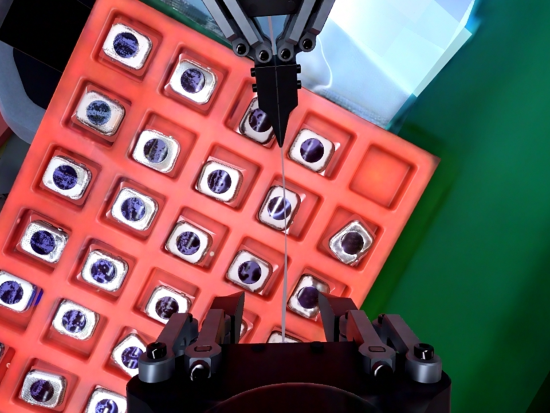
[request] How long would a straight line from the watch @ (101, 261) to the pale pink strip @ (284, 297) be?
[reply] 24.2 cm
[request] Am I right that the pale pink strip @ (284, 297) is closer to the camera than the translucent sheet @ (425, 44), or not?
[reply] yep
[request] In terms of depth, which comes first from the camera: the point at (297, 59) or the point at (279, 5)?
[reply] the point at (279, 5)
